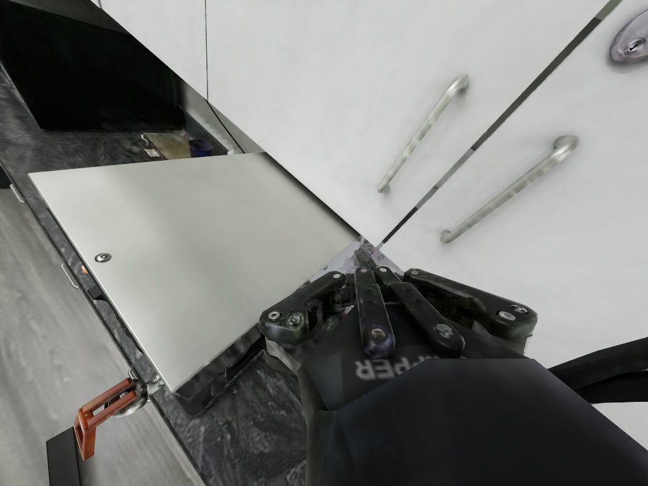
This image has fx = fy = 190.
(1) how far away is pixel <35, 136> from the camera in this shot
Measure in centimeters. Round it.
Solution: 66
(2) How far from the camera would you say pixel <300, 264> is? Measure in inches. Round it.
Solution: 8
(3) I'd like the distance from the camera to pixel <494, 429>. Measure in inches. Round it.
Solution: 1
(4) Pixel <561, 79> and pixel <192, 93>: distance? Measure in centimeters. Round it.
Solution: 123
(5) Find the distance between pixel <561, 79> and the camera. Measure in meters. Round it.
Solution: 0.13
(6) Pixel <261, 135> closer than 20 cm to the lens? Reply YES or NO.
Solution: NO.
